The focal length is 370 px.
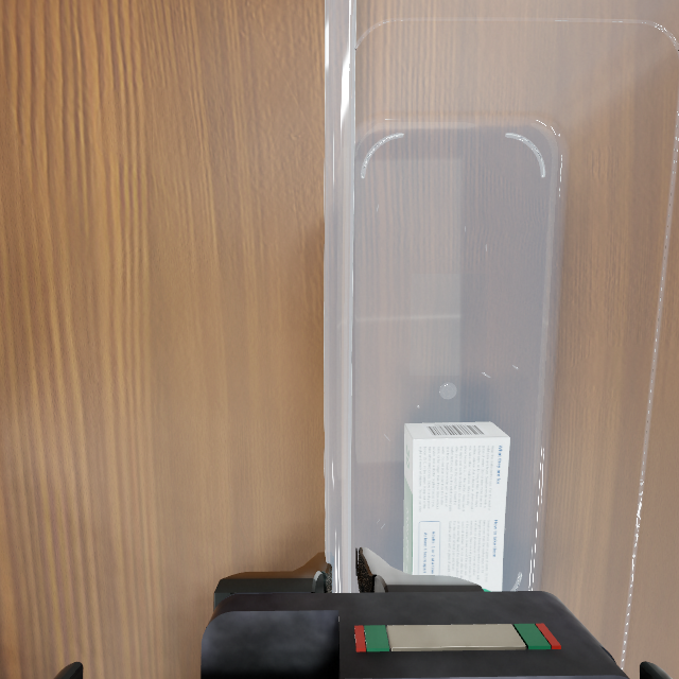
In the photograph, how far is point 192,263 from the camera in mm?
206

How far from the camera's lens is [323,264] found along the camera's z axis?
20.5 cm

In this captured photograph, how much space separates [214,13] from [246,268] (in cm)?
13.1

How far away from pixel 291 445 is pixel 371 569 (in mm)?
117

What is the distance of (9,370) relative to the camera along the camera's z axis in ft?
0.706

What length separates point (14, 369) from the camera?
0.705ft

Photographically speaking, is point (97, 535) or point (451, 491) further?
point (97, 535)

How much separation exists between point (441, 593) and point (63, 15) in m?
0.298

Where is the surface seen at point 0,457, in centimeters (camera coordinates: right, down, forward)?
(-20.6, 7.2, 22.2)

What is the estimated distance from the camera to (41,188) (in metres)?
0.202

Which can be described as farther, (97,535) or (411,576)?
(97,535)

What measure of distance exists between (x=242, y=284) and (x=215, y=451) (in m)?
0.101

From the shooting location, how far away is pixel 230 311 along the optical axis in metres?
0.209

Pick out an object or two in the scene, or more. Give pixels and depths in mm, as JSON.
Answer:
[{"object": "white box", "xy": [464, 537], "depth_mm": 195}]

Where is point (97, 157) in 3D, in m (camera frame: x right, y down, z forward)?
(-0.132, -0.099, 0.199)

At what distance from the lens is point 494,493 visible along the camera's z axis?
19.2cm

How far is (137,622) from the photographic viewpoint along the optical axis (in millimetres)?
235

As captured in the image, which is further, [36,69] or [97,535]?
[97,535]
